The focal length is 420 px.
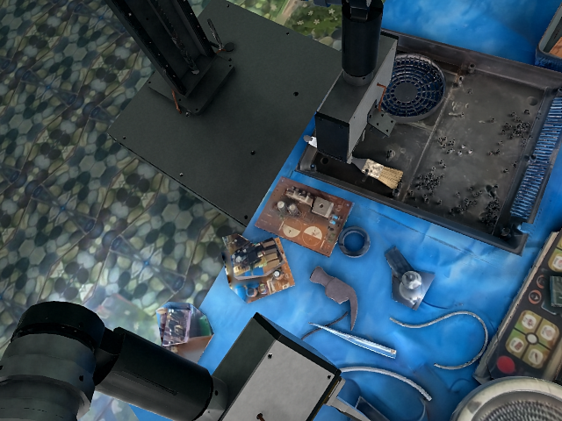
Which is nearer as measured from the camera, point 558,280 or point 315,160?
point 558,280

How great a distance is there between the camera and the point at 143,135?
1110mm

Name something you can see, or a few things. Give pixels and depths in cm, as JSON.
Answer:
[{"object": "dark rectangular tray", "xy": [491, 108], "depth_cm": 69.7}, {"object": "light grey cord", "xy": [426, 395], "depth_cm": 59.3}, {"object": "large brown circuit board", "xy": [281, 217], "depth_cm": 71.7}, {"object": "paint brush", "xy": [393, 177], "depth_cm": 67.9}, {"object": "grey metal bracket", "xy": [406, 292], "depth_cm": 64.2}]

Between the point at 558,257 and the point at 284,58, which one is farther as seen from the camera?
the point at 284,58

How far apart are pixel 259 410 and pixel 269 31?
3.370 feet

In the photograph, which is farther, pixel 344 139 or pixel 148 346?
pixel 344 139

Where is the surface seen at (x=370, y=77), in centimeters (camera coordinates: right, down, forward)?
(10.7, -16.0, 50.7)

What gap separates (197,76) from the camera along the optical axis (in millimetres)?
1066

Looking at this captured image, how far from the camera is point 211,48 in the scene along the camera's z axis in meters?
1.055

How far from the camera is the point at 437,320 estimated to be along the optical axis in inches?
24.51

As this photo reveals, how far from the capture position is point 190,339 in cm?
68.4

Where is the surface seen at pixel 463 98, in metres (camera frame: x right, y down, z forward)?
(0.307, -0.189, 0.711)

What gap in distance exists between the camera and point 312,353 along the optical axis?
13.68 inches

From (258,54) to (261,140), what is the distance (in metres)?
0.254

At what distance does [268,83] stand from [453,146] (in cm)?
55.2

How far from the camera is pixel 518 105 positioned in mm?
689

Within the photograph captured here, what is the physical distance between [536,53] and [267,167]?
0.577 meters

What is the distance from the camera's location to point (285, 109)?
1.053 metres
